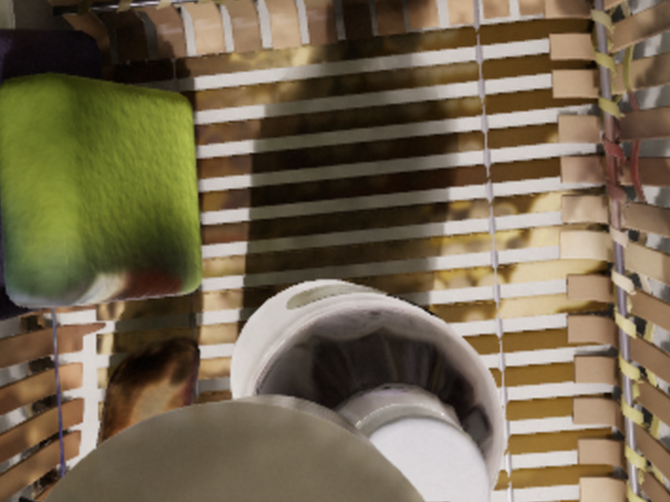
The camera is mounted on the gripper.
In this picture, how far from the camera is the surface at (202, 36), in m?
Close to 0.452 m.
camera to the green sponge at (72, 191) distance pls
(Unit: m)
The depth is 0.370 m.
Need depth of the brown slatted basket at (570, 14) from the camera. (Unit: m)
Its depth is about 0.463 m.
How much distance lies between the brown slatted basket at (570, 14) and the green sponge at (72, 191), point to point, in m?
My estimate is 0.193 m.
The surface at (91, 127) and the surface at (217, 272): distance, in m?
Around 0.093 m.
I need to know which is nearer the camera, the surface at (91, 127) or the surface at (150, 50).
The surface at (91, 127) is closest.
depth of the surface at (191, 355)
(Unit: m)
Depth: 0.420 m.
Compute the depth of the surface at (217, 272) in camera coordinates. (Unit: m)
The surface at (217, 272) sits about 0.456 m away.
